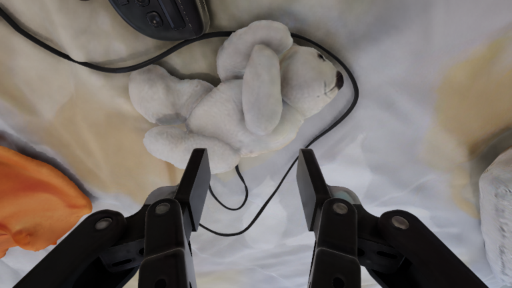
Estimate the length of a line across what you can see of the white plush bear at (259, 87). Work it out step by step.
Actual size ≈ 16.9 cm
Opposite edges: (144, 135), (328, 60)
Size in the image = √((328 - 144)² + (135 - 60)²) = 199 px
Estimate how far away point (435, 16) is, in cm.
21.2
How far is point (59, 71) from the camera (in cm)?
23.6
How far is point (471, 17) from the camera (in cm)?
21.4
